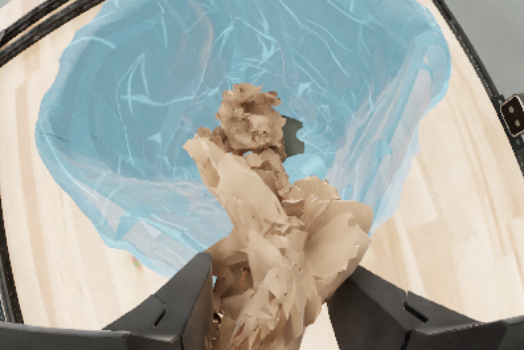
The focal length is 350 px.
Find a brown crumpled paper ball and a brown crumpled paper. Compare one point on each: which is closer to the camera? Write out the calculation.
Brown crumpled paper ball: pixel (242, 122), depth ≈ 34.1 cm
Brown crumpled paper: pixel (299, 273), depth ≈ 7.2 cm
Comparison: 7.2 < 34.1
Answer: brown crumpled paper
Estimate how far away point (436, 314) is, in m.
0.064
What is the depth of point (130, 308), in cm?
41.7
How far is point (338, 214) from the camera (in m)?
0.087
